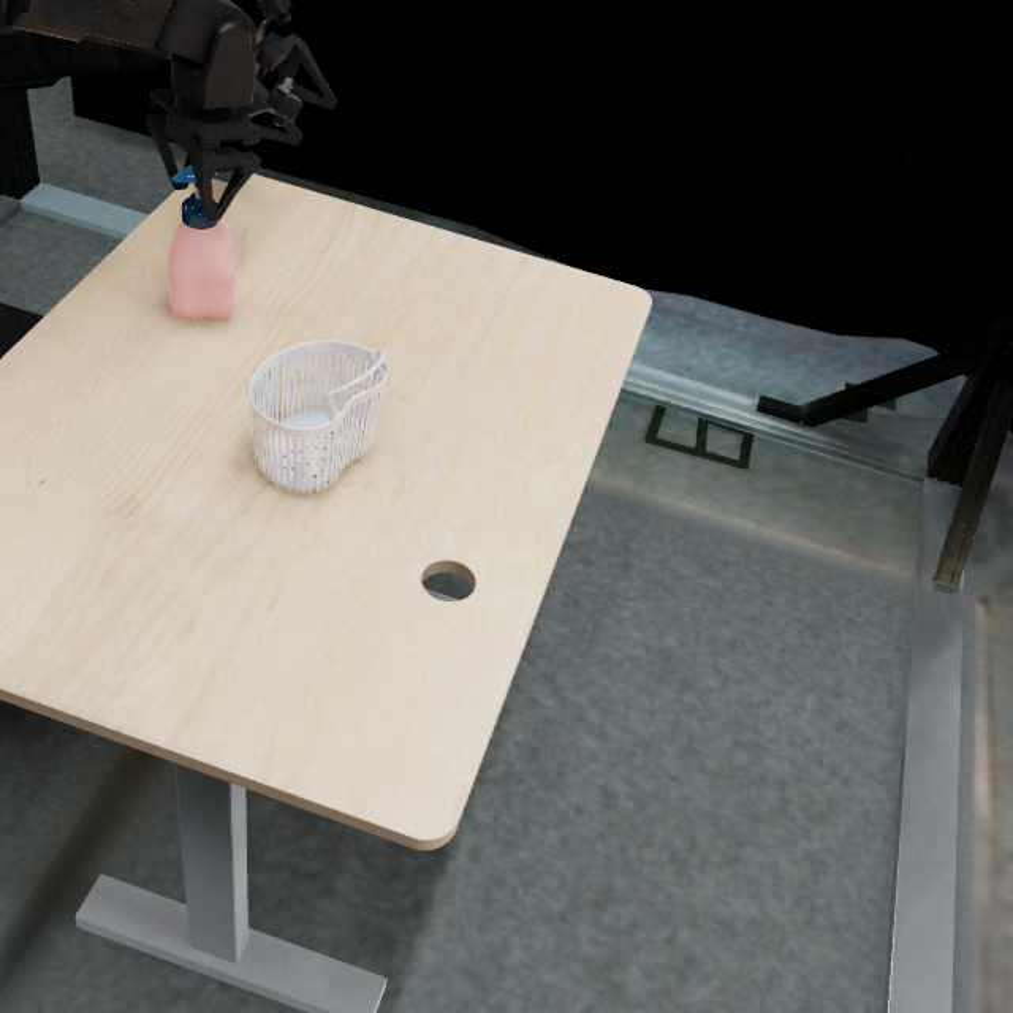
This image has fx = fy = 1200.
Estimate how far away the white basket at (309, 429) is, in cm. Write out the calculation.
True span ≈ 15.1 cm
Opposite edges: (298, 492), (325, 340)
Apparent span = √((325 − 298)² + (492 − 340)²) = 154 px
Depth = focal length × true span ÷ apparent span = 1200 × 15.1 ÷ 154 = 117.7 cm
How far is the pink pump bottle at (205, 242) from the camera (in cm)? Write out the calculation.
True span ≈ 6.3 cm
Opposite edges: (170, 242), (232, 242)
Apparent span = 232 − 170 = 62 px
Depth = focal length × true span ÷ apparent span = 1200 × 6.3 ÷ 62 = 121.9 cm
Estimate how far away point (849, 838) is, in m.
1.68
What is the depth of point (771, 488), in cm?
217.8
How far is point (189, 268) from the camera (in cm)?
125.1
